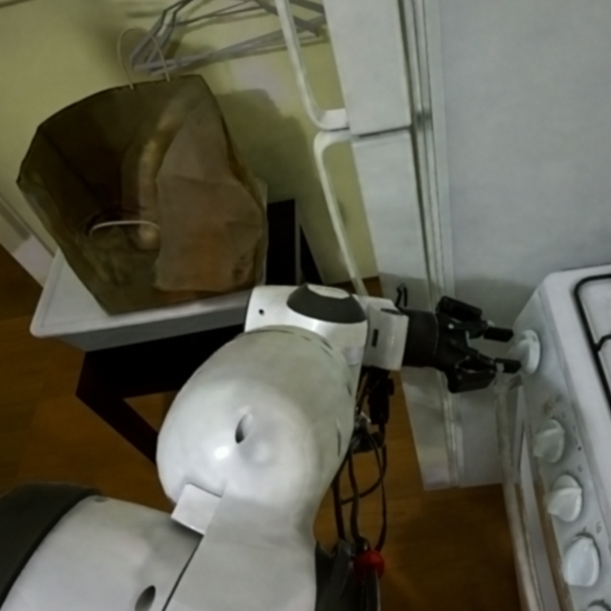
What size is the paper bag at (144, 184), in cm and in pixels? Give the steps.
Actual size ≈ 47.9 cm
Edges: (85, 97), (220, 295)
Size in pixels = √((220 − 85)² + (295 − 97)²) = 240 px
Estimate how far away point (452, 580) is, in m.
1.477
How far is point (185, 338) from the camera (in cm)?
150.7
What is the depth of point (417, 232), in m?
0.813
